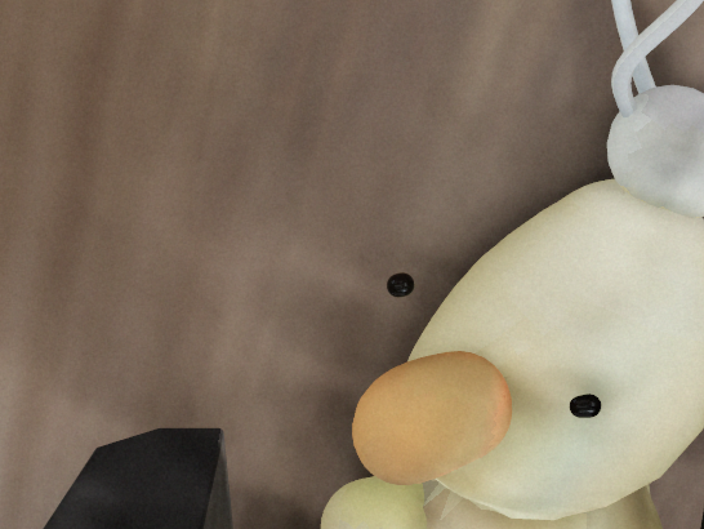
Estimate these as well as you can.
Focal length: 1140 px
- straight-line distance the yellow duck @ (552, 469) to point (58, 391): 0.065 m
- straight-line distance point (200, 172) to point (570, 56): 0.042 m
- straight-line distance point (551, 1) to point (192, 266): 0.050 m
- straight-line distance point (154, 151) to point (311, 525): 0.055 m
